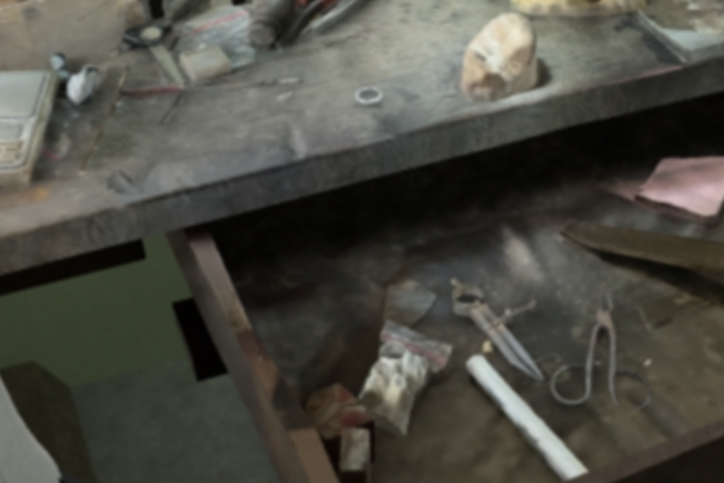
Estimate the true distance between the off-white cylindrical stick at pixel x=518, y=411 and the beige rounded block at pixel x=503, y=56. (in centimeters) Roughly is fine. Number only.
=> 27
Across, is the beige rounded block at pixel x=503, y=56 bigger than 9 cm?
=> no
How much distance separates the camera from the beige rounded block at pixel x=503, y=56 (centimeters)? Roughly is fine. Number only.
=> 114
